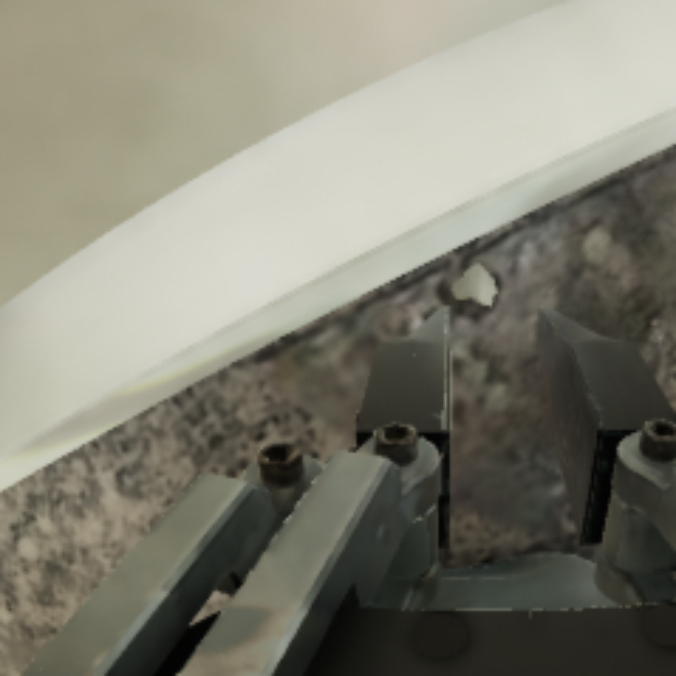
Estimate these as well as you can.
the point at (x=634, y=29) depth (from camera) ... 11.5 cm
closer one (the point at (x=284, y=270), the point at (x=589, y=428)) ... the point at (x=589, y=428)
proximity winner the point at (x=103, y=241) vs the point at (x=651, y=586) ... the point at (x=651, y=586)
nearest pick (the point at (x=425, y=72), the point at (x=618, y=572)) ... the point at (x=618, y=572)
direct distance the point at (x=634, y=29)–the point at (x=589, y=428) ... 9.6 cm
